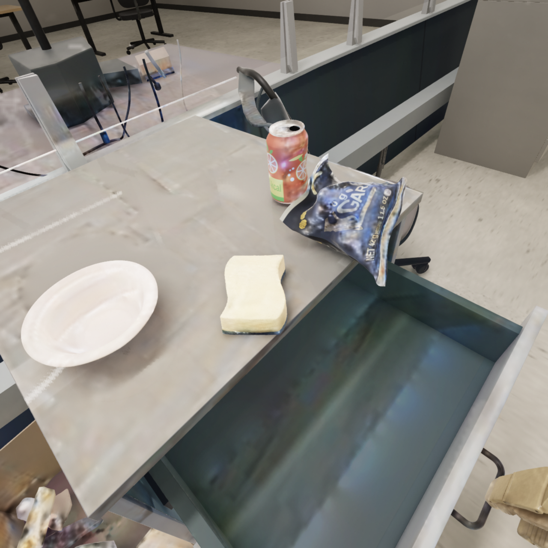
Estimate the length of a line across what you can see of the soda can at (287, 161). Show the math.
Physical span ≈ 12.9 cm
Opposite edges: (287, 119), (287, 203)
Apparent span = 203 - 119 = 84 px
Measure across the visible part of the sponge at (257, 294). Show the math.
Physical span ≈ 6.9 cm
Opposite edges: (227, 295), (284, 294)
Apparent span = √((284 - 227)² + (295 - 294)²) = 57 px
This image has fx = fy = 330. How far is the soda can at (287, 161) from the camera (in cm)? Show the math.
Depth = focal length · physical span / apparent span = 330 · 12.9 / 84 = 50.7 cm
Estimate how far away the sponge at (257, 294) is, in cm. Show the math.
Depth = focal length · physical span / apparent span = 330 · 6.9 / 57 = 39.9 cm
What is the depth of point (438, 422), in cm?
52.4
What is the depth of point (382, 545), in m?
0.43
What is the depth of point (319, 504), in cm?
46.1
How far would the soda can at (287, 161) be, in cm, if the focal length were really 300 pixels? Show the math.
Depth = focal length · physical span / apparent span = 300 · 12.9 / 84 = 46.1 cm
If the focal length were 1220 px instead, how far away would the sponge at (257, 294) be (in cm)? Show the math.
Depth = focal length · physical span / apparent span = 1220 · 6.9 / 57 = 147.7 cm
